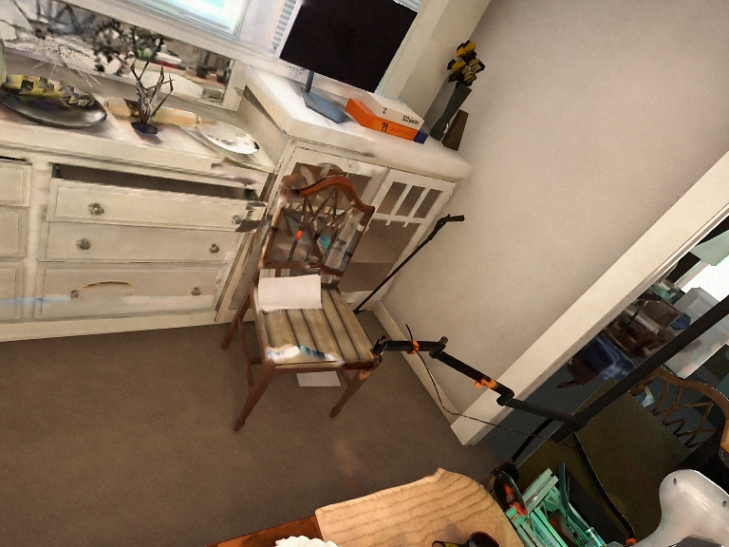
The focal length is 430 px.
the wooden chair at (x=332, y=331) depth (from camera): 1.7 m
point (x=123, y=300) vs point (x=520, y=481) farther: Point (x=123, y=300)
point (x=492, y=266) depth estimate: 2.1 m
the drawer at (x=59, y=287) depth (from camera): 1.5 m
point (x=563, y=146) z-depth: 1.9 m
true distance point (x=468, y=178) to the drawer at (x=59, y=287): 1.8 m
